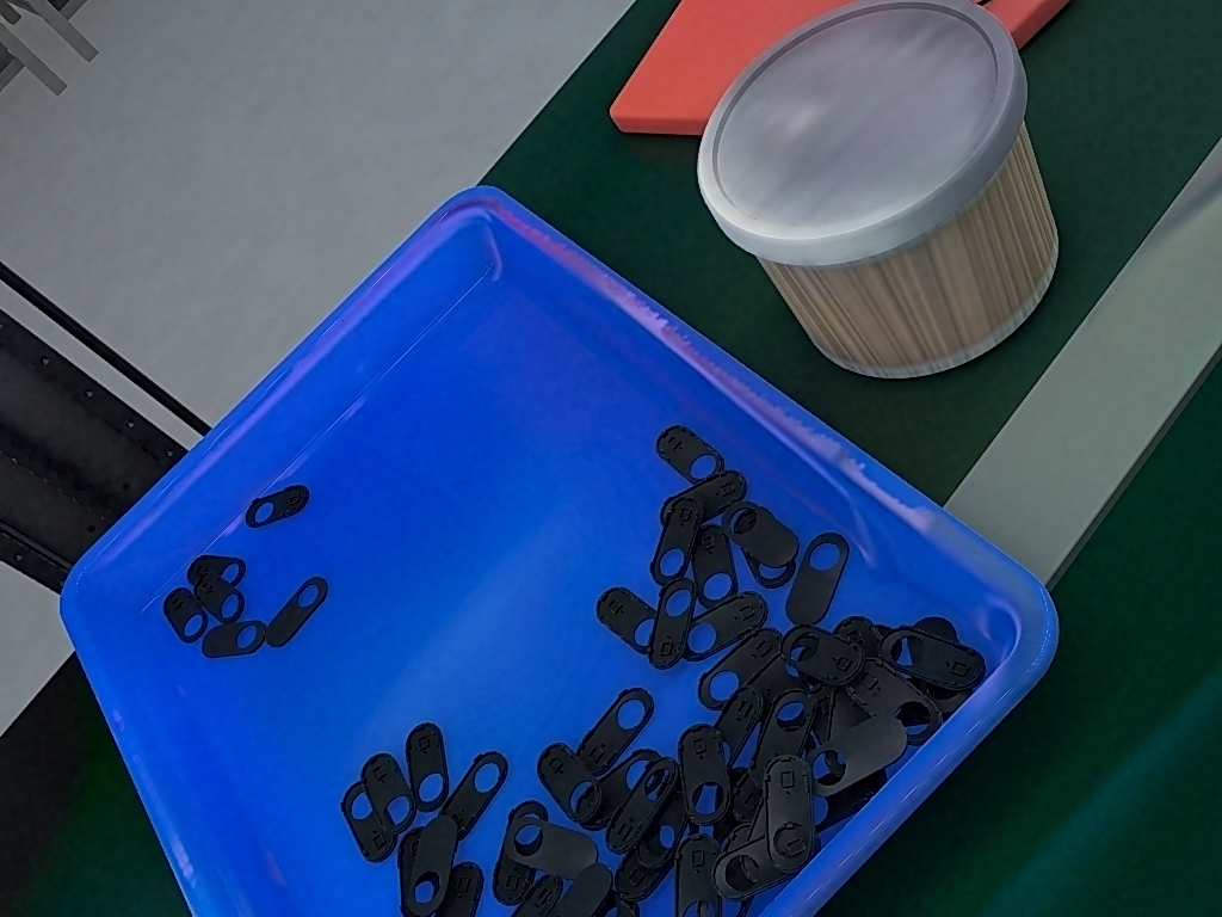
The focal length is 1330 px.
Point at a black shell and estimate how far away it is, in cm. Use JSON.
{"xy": [214, 641], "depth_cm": 52.8}
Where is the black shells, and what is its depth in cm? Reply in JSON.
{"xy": [760, 644], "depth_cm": 41.0}
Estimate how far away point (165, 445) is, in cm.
98.6
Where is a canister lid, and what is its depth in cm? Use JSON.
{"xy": [803, 165], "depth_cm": 40.4}
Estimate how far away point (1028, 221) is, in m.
0.409
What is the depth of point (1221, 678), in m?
0.350
